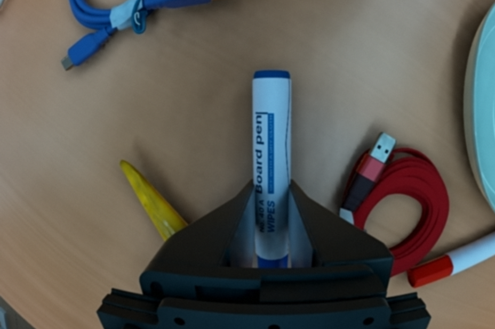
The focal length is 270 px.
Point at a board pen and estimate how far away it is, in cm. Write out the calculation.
Pixel: (274, 154)
Endpoints: (253, 165), (290, 165)
Size in pixels = 290 − 253 = 37 px
True size ≈ 1.8 cm
Depth = focal length × true size ÷ size in pixels = 270 × 1.8 ÷ 37 = 13.1 cm
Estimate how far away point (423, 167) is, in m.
0.15
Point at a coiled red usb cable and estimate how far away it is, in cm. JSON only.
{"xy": [394, 177], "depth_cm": 14.8}
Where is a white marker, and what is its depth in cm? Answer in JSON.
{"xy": [488, 247], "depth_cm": 15.0}
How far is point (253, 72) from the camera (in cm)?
15.3
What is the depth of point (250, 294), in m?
0.06
